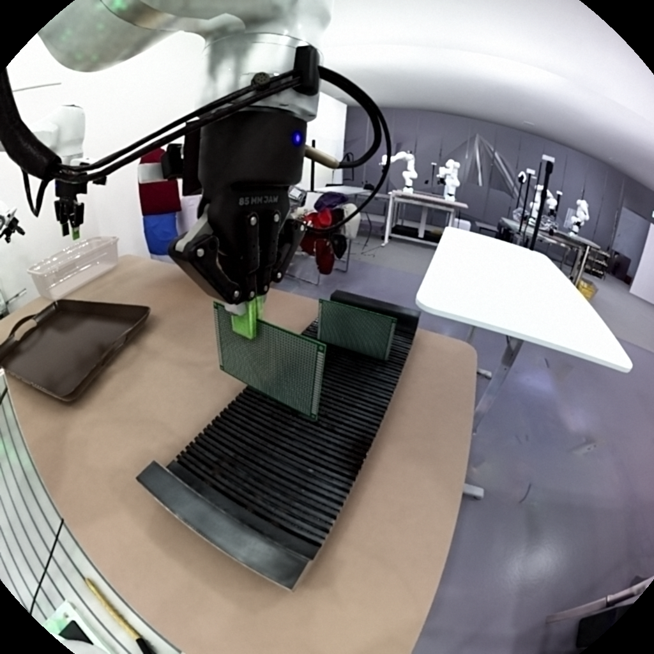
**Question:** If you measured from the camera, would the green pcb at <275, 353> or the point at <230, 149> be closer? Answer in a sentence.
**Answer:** Looking at the green pcb at <275, 353> and the point at <230, 149>, the camera sits closer to the point at <230, 149>.

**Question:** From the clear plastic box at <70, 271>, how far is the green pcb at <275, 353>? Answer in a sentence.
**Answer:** A straight line from the clear plastic box at <70, 271> to the green pcb at <275, 353> would be 83cm long.

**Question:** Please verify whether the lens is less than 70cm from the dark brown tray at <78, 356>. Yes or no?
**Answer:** Yes.

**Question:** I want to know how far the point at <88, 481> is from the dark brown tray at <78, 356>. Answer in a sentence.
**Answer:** The real-world distance between the point at <88, 481> and the dark brown tray at <78, 356> is approximately 29cm.

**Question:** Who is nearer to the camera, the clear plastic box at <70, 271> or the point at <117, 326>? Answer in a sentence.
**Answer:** The nearer to the camera, of the clear plastic box at <70, 271> and the point at <117, 326>, is the point at <117, 326>.

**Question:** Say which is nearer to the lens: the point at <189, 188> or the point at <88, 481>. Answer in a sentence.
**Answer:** Of the point at <189, 188> and the point at <88, 481>, the lower depth value goes to the point at <189, 188>.

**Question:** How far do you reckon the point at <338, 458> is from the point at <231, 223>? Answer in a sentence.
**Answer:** The real-world distance between the point at <338, 458> and the point at <231, 223> is approximately 25cm.

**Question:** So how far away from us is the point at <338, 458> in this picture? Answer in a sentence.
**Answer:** The point at <338, 458> has a depth from the camera of 28cm.

